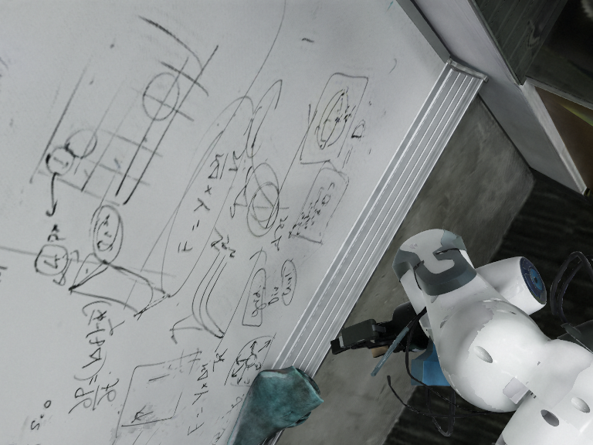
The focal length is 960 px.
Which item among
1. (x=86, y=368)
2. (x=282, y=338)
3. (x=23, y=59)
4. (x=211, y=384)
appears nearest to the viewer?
(x=23, y=59)

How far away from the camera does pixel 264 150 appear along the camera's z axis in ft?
4.454

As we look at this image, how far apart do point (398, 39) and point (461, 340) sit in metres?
0.699

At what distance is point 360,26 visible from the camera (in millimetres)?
1411

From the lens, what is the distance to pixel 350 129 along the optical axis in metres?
1.526

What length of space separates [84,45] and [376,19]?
569mm

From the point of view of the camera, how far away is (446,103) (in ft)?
5.581

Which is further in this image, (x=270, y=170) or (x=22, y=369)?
(x=270, y=170)

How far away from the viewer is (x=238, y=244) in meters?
1.417

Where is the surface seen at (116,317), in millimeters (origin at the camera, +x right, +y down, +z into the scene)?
(-238, 125, 1258)

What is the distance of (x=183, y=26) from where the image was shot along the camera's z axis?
1.105m

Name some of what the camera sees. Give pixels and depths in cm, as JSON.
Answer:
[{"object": "marker sketch", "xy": [132, 429], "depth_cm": 141.8}]

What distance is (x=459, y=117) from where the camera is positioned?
5.503ft

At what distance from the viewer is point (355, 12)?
138.3cm

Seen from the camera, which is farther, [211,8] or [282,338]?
[282,338]

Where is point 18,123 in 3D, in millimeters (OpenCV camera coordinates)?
(-285, -101, 974)

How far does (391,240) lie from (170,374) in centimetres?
47.5

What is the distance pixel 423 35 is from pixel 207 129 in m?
0.509
